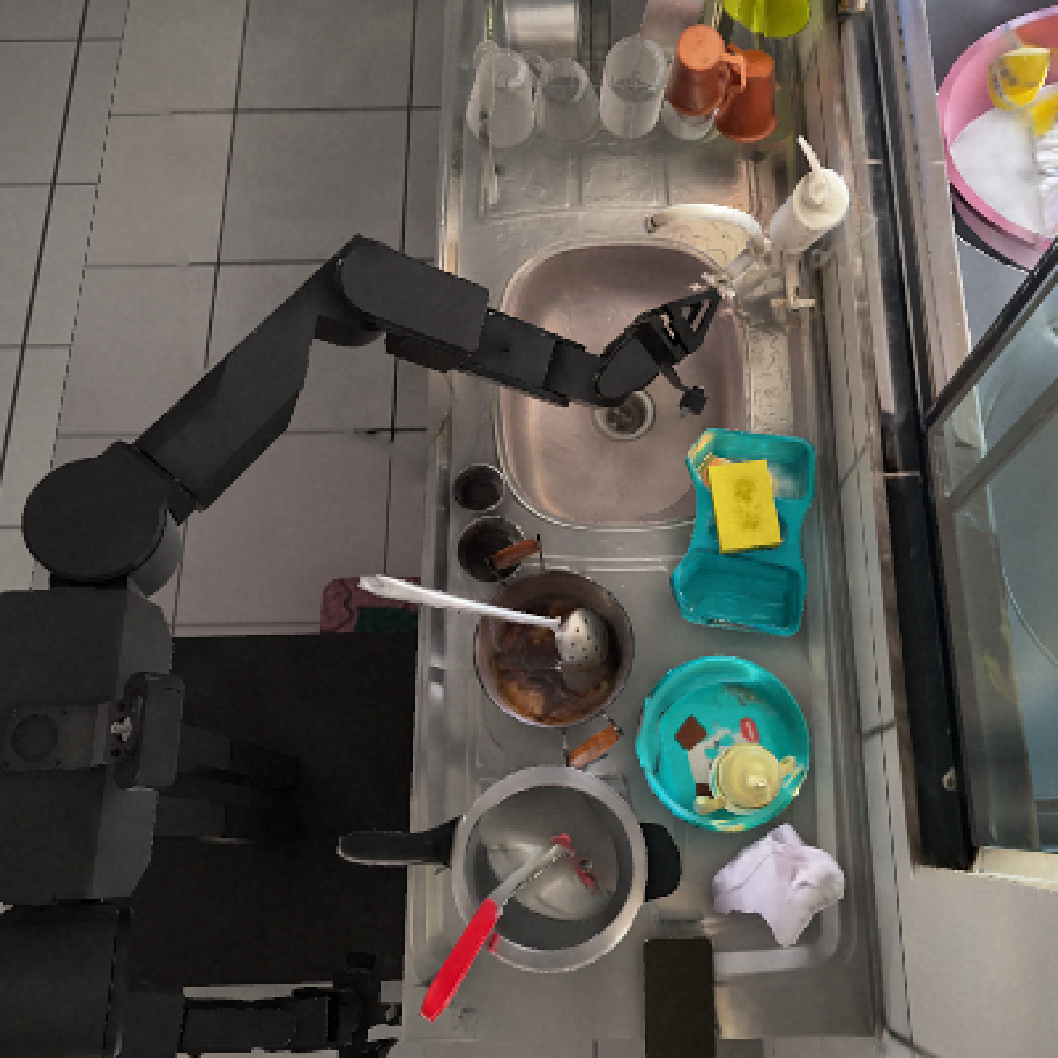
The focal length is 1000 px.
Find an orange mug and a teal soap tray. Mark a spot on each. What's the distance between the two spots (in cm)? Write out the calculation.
Orange mug: at (755, 109), depth ~ 128.8 cm
Teal soap tray: at (736, 580), depth ~ 123.1 cm
Offset in the image plane ~ 60.3 cm
Depth offset = 128.8 - 123.1 = 5.7 cm
Total distance = sqrt(offset in the image plane**2 + depth offset**2) = sqrt(60.3**2 + 5.7**2) = 60.6 cm
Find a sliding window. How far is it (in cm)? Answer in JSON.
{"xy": [887, 257], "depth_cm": 116.8}
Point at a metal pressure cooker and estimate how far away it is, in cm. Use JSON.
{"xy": [641, 866], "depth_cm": 97.7}
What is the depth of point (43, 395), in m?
2.30
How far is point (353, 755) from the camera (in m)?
1.82
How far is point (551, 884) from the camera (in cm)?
103.4
